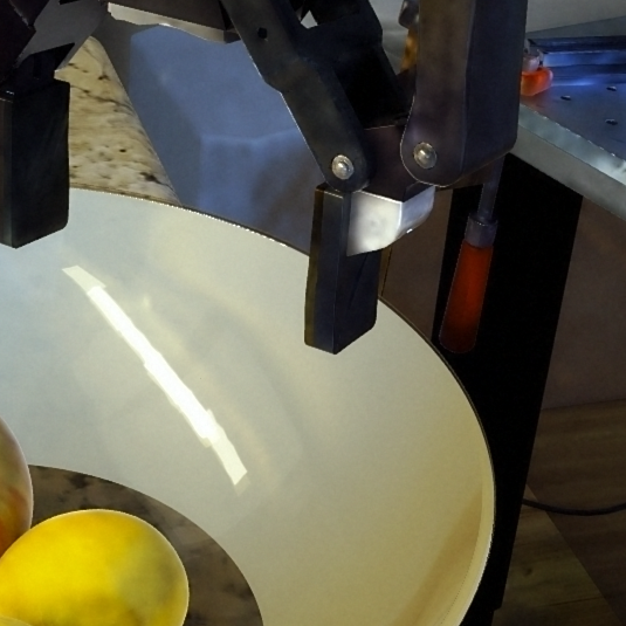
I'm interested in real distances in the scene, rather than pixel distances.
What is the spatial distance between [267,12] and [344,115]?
0.025 meters

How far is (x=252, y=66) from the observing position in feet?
7.296

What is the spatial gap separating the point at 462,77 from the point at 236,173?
1.750 m

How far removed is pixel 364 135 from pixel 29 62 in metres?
0.092

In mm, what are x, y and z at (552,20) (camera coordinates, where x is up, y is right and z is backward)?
(208, 171, -1041)

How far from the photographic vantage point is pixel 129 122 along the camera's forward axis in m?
0.827

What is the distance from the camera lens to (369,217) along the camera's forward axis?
0.302 meters

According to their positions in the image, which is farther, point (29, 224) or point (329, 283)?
point (29, 224)

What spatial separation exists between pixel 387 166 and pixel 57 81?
99mm

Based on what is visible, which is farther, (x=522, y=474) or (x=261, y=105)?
(x=261, y=105)

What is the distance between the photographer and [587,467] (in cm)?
214.7

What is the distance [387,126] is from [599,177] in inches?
21.78

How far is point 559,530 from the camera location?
2.012 meters

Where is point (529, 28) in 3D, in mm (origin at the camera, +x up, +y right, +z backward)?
(198, 151, -1021)

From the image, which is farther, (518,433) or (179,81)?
(179,81)

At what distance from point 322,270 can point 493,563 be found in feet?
2.849

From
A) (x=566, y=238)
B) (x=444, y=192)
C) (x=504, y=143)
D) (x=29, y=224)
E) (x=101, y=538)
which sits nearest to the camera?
(x=504, y=143)

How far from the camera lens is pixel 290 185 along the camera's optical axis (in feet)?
6.814

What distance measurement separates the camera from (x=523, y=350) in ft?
3.393

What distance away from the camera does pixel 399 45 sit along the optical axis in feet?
3.177

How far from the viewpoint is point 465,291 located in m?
0.944

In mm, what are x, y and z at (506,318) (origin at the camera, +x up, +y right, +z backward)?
(-4, 134, -1015)

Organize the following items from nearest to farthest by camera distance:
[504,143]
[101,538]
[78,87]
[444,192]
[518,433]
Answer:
[504,143] < [101,538] < [78,87] < [518,433] < [444,192]
